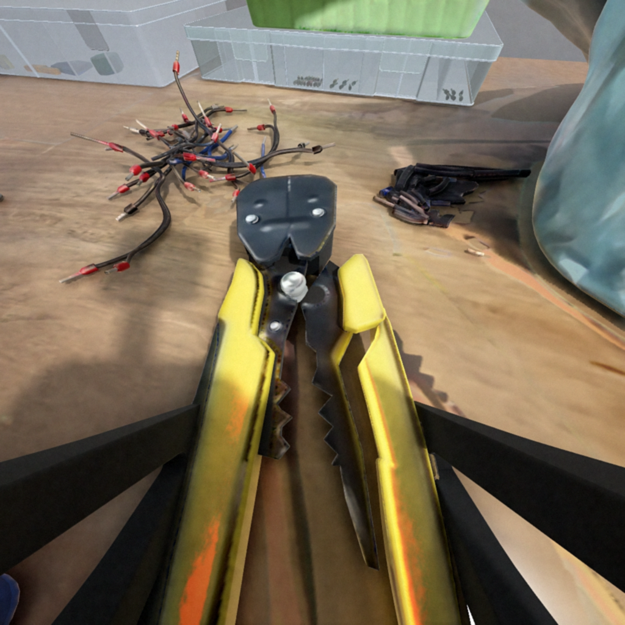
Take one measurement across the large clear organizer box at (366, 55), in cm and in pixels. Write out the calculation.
Real size: about 32.5 cm
Edges: (194, 52), (496, 58)
Apparent size = sqrt((496 - 194)^2 + (58 - 52)^2) = 302 px
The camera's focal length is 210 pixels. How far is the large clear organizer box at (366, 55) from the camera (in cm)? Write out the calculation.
Depth = focal length * real size / apparent size = 210 * 32.5 / 302 = 22.6 cm
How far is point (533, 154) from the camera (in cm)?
17.5
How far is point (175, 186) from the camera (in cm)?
15.3
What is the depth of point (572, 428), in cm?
7.6
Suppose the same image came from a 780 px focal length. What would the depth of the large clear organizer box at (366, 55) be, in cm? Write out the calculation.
Depth = focal length * real size / apparent size = 780 * 32.5 / 302 = 83.9 cm
